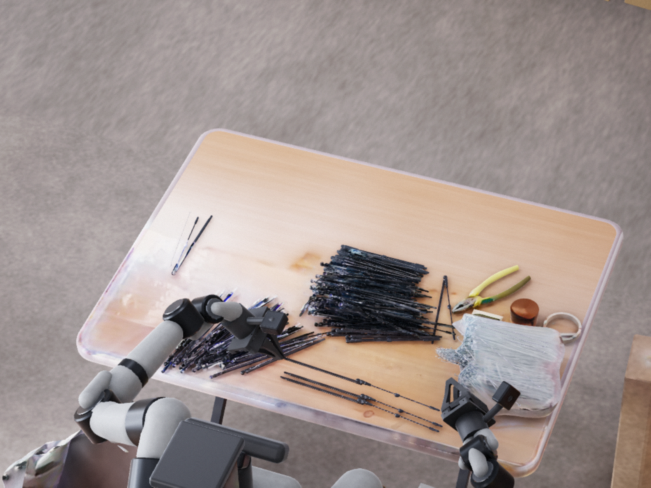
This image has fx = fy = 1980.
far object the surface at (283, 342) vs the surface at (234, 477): The surface at (283, 342)
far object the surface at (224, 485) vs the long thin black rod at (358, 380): The long thin black rod at (358, 380)
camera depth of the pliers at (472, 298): 13.5 ft
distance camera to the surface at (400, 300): 13.4 ft
